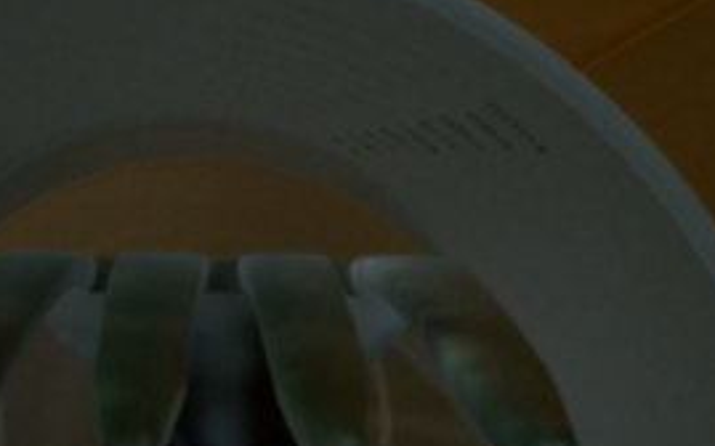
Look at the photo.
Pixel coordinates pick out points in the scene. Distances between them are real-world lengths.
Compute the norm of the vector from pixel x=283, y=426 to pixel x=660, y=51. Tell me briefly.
approx 0.176 m
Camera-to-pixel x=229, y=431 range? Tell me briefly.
Looks like 0.103 m.
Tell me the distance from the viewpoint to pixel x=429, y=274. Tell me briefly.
The depth is 0.064 m.
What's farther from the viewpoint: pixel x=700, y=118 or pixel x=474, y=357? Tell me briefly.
The farther one is pixel x=700, y=118.
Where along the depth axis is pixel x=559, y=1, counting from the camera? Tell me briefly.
0.261 m.
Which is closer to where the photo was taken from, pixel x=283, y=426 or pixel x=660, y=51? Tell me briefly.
Pixel x=283, y=426 is closest.
